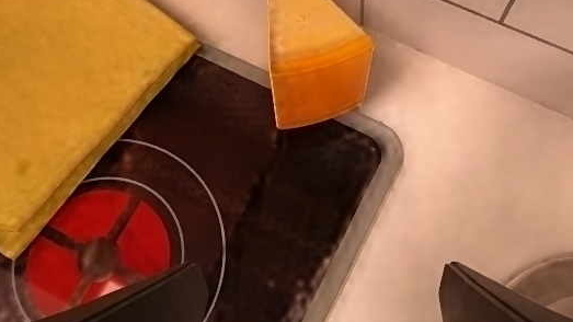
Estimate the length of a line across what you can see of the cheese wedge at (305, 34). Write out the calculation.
True span ~ 3.1 cm
Opposite edges: (268, 35), (365, 33)
Span in pixels = sqrt((365 - 268)**2 + (35 - 33)**2) = 97 px
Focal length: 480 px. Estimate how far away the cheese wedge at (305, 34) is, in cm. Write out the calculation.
Depth = focal length * true span / span in pixels = 480 * 3.1 / 97 = 15.3 cm
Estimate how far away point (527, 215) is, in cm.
18.1
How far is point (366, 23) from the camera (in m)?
0.196
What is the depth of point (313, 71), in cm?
15.1
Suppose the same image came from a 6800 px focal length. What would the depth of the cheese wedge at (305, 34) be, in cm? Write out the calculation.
Depth = focal length * true span / span in pixels = 6800 * 3.1 / 97 = 217.3 cm
